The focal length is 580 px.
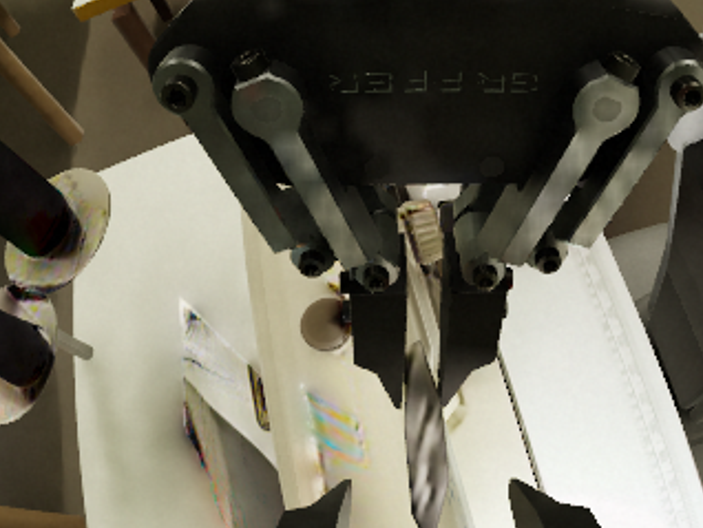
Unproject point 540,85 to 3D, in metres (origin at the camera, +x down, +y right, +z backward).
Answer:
(-0.029, 0.030, -0.086)

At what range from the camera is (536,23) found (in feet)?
0.26

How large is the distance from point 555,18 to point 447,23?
0.02 meters

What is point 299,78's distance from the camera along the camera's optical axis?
0.282ft

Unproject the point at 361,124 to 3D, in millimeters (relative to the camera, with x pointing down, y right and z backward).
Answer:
(-23, 1, -94)

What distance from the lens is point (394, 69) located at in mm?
86

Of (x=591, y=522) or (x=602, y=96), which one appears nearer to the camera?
(x=602, y=96)

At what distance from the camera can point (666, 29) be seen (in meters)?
0.08

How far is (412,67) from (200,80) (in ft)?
0.10

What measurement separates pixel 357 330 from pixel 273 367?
0.498ft

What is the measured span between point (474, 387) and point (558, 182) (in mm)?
380

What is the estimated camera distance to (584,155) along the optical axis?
8.8cm

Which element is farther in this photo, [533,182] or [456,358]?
[456,358]

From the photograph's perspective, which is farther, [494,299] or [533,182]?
[494,299]

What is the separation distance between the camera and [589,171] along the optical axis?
0.10m

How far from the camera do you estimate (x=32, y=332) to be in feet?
1.19

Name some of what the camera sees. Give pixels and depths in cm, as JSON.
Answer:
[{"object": "pointed grey metallic blade", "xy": [423, 495], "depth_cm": 15.1}]

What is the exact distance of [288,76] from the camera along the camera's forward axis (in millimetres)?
83
